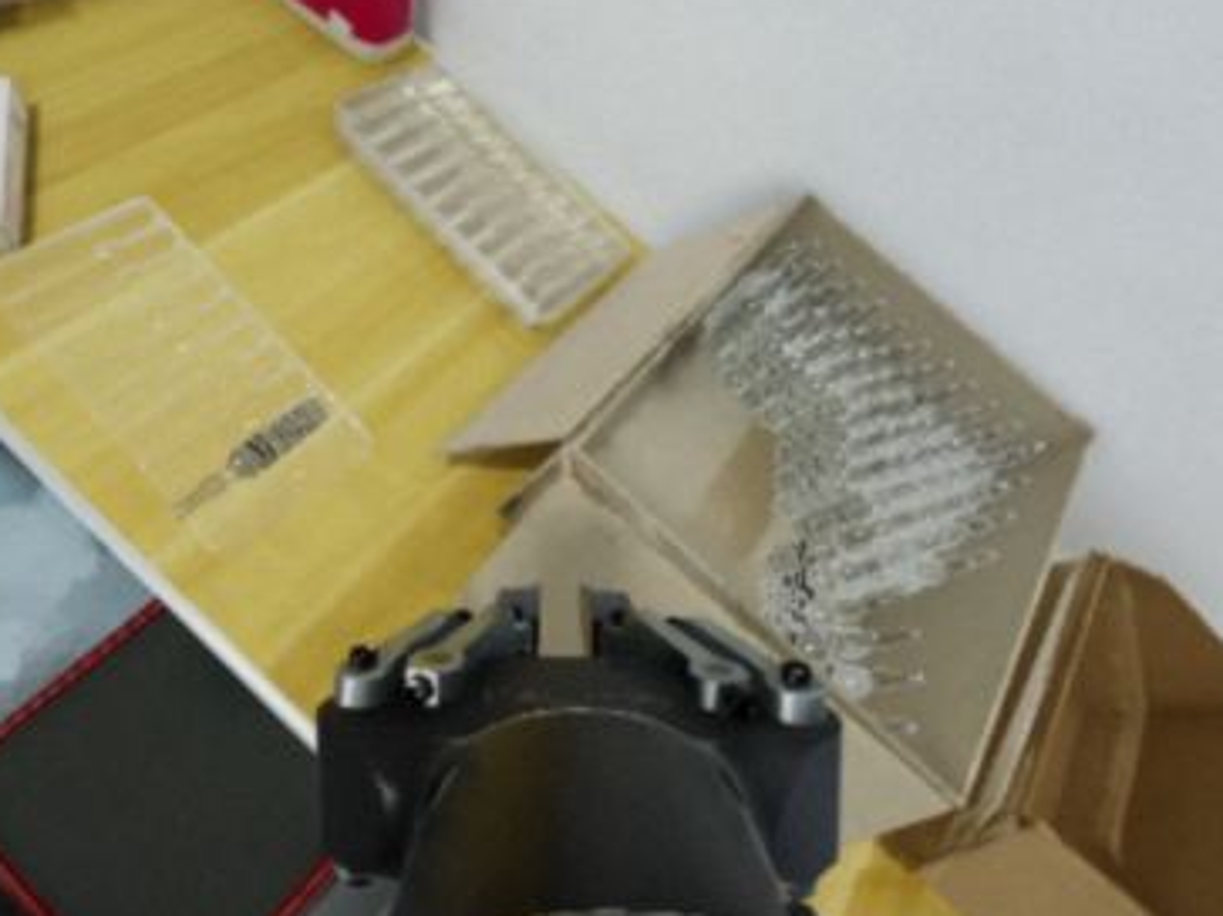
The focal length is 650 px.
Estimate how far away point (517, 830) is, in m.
0.066
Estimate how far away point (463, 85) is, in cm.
47.4
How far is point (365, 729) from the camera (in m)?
0.108
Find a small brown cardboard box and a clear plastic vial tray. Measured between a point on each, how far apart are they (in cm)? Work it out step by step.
Small brown cardboard box: pixel (1079, 833), depth ≈ 38.4 cm
Clear plastic vial tray: pixel (163, 365), depth ≈ 36.3 cm
Gap across the image ≈ 60.0 cm
Depth gap = 38.4 - 36.3 = 2.1 cm
Distance = sqrt(gap across the image^2 + depth gap^2) = sqrt(60.0^2 + 2.1^2) = 60.0 cm
